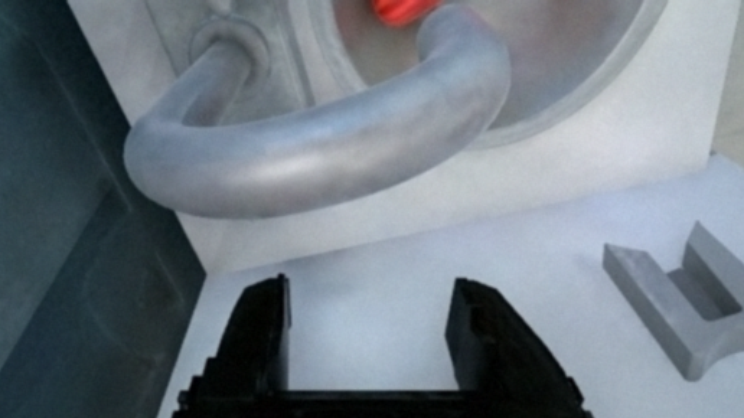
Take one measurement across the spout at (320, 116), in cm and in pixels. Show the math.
Real size ≈ 8.3 cm
Edges: (124, 147), (508, 88)
Apparent size = √((508 − 124)² + (147 − 88)²) = 389 px
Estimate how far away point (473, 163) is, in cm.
25.9
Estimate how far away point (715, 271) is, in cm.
18.4
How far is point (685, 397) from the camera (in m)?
0.162
